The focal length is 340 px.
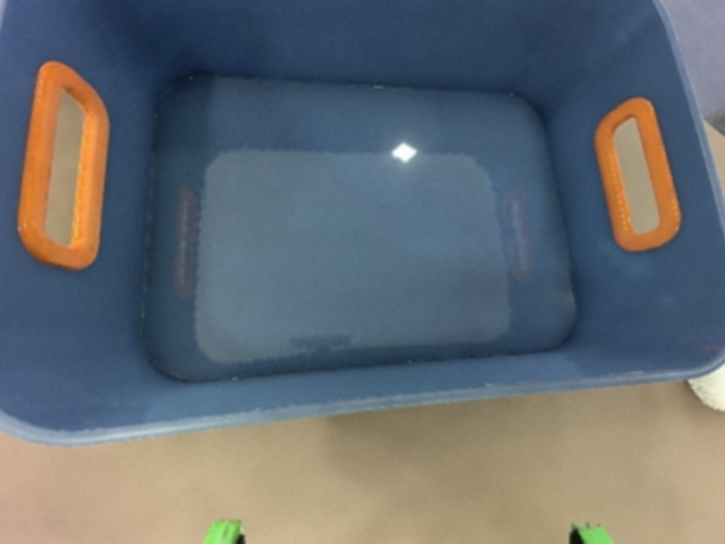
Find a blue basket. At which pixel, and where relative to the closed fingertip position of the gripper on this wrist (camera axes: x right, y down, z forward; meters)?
(420, 186), offset (0.025, -0.127, 0.112)

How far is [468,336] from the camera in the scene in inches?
7.94

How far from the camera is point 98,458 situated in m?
0.180

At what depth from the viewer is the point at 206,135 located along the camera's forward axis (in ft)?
0.685

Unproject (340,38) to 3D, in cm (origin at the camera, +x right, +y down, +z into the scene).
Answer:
(-1.2, -13.4, 19.5)

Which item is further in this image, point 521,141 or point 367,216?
point 521,141

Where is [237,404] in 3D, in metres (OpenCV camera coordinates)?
(-0.041, 0.044, 0.115)

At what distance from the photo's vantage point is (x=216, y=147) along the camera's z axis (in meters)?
0.208

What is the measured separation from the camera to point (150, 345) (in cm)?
18.3

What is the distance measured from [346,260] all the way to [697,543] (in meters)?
0.285

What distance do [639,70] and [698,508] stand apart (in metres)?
0.272

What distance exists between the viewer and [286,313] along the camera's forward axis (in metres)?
0.192

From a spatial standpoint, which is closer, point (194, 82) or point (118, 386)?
point (118, 386)

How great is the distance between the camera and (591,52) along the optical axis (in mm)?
193

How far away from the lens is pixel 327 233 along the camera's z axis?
0.203 metres

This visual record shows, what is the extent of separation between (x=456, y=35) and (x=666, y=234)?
157 mm

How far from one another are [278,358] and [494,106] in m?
0.224

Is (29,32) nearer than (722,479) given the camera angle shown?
Yes
